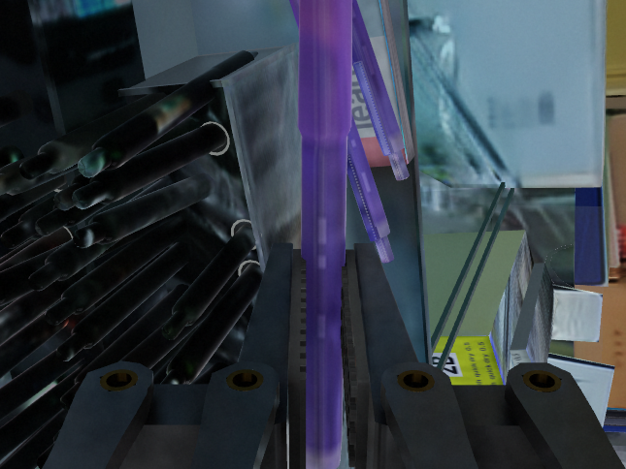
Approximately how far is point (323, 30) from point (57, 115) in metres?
0.159

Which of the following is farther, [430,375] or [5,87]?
[5,87]

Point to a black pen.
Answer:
(214, 280)

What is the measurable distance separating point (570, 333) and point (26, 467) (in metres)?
0.565

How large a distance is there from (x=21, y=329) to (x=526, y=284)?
482 mm

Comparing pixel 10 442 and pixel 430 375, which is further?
pixel 10 442

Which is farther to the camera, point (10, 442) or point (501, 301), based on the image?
point (501, 301)

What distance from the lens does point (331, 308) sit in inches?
7.37

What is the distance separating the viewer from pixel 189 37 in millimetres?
378

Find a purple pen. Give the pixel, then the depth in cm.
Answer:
(357, 179), 35.8 cm

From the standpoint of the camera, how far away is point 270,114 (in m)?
0.340

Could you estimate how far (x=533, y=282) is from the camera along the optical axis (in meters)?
0.708

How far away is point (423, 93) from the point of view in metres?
0.667

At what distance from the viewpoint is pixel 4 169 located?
260 mm

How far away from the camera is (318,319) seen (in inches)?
7.40

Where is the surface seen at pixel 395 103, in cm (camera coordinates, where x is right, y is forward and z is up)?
(3.5, 35.0, 5.6)

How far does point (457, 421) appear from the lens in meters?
0.123

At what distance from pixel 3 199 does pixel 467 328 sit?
0.387 metres

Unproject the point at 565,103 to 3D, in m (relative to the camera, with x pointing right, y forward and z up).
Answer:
(0.192, 0.631, 0.100)
